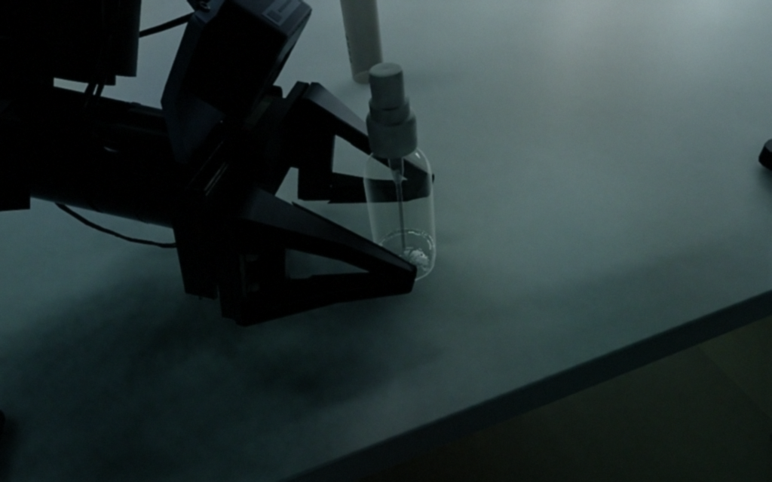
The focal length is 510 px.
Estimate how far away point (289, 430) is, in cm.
21.7
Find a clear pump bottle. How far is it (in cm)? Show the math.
Pixel: (384, 180)
Opposite edges: (363, 173), (431, 169)
Span in the image = √((431 - 363)² + (173 - 169)²) = 68 px
Real span ≈ 3.1 cm
Depth = focal length × real span / span in the image = 510 × 3.1 / 68 = 23.2 cm
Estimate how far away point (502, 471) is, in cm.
90.8
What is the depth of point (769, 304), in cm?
25.2
